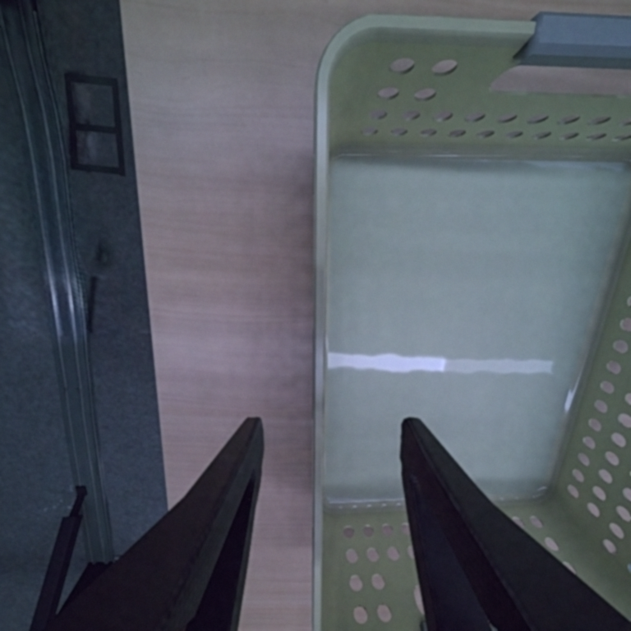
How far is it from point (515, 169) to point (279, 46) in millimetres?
147

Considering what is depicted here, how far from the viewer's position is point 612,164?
177 mm

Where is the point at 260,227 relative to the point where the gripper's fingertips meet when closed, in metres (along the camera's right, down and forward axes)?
(-0.039, -0.090, 0.080)

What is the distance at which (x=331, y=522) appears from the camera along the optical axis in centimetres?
23.1

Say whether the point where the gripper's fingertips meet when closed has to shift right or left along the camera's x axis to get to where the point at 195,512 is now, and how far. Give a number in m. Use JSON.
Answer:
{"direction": "left", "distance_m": 0.029}

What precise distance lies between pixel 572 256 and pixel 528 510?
20.3cm

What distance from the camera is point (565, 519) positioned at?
0.755ft

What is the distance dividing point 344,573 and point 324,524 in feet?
0.103

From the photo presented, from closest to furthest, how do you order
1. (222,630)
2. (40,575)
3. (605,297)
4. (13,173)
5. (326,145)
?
(222,630) < (326,145) < (605,297) < (13,173) < (40,575)

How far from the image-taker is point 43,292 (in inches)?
30.86

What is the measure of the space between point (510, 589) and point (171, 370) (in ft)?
0.665

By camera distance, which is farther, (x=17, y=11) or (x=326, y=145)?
(x=17, y=11)

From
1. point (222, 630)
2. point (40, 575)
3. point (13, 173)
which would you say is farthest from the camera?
point (40, 575)

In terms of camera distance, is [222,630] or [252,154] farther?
[252,154]

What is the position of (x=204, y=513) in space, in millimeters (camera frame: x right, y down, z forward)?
(-22, 39, 58)

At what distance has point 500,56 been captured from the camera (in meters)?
0.097

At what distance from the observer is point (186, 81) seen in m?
0.156

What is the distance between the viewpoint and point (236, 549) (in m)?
0.077

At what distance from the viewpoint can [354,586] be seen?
0.903 feet

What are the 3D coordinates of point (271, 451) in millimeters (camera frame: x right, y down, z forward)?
(-33, 103, 226)

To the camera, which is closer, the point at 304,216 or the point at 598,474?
the point at 304,216

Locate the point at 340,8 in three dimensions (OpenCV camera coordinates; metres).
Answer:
(0.013, -0.155, 0.150)

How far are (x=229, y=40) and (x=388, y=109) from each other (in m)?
0.094

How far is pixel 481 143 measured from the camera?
0.162 metres

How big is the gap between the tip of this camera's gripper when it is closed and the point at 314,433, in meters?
0.031

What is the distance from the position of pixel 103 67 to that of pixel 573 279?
938 millimetres

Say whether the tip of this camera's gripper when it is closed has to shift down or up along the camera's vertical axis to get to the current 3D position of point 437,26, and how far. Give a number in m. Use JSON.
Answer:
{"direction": "up", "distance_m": 0.122}
